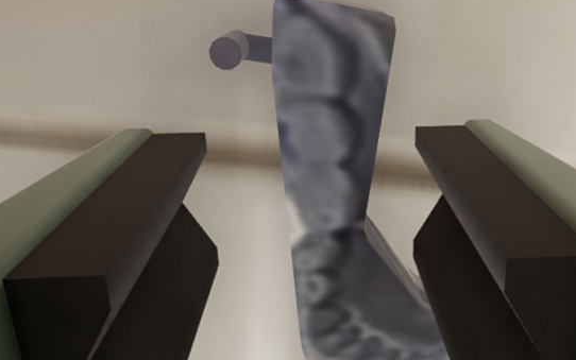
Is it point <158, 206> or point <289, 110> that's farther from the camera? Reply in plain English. point <289, 110>
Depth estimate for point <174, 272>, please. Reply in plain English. 84 mm.
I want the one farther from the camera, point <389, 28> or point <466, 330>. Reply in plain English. Point <389, 28> is further away.
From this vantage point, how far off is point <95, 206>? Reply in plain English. The camera is 67 mm from point <95, 206>.
